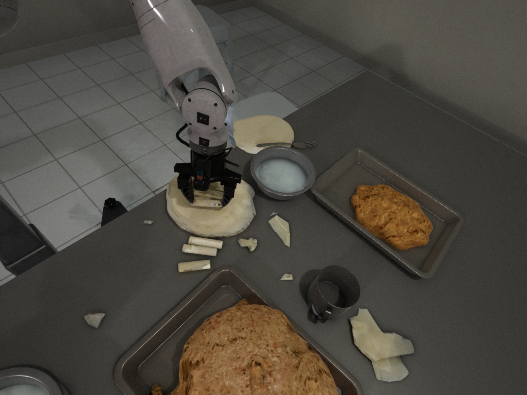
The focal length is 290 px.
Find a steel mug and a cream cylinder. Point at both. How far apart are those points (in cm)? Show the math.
Steel mug: at (329, 298), depth ≈ 67.6 cm
Cream cylinder: at (206, 203), depth ≈ 70.6 cm
Offset in the image plane ≈ 36.6 cm
Depth offset = 70.6 - 67.6 = 3.0 cm
Distance = sqrt(offset in the image plane^2 + depth offset^2) = sqrt(36.6^2 + 3.0^2) = 36.7 cm
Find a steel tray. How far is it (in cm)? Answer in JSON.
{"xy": [327, 192], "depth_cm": 87.5}
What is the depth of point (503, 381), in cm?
62.3
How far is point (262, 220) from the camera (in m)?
0.79
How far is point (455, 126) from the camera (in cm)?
119.9
